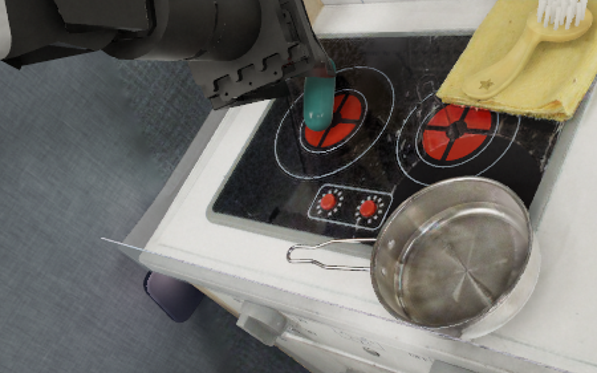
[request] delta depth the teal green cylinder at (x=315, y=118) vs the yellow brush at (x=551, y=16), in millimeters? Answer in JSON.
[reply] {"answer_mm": 91}
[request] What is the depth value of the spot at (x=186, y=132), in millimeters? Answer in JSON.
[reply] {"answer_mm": 758}
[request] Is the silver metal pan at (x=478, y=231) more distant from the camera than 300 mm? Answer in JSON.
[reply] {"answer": true}
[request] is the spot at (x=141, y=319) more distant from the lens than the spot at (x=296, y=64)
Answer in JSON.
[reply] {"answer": true}
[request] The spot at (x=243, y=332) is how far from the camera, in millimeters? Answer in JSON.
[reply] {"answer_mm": 843}
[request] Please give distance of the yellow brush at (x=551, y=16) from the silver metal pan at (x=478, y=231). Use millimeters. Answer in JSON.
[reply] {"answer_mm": 152}
